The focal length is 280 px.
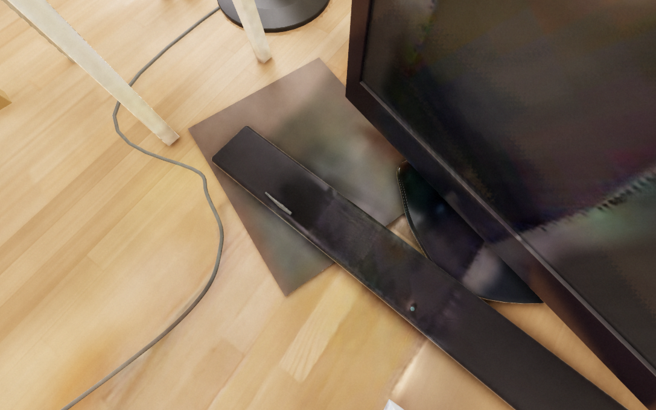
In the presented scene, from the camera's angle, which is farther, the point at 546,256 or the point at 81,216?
the point at 81,216

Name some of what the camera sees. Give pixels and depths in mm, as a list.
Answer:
- sound bar (476, 333): 502 mm

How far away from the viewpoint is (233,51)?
770 mm

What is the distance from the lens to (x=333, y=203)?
23.09 inches

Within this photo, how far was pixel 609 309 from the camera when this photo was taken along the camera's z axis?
391 millimetres

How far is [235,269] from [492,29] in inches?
22.16

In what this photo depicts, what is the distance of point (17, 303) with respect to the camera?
1.879 feet

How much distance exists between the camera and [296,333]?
1.766 ft

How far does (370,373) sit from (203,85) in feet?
2.539

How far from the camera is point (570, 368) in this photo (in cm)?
48.2

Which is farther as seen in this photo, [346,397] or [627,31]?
[346,397]

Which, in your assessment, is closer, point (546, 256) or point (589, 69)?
point (589, 69)

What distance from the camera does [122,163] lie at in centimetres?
66.8

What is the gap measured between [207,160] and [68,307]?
15.61 inches

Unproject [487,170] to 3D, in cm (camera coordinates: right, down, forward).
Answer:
(24.3, -5.3, 42.1)

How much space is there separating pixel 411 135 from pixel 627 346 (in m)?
0.446

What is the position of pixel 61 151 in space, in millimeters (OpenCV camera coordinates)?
(-644, -131, 684)

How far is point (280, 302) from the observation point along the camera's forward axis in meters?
0.557
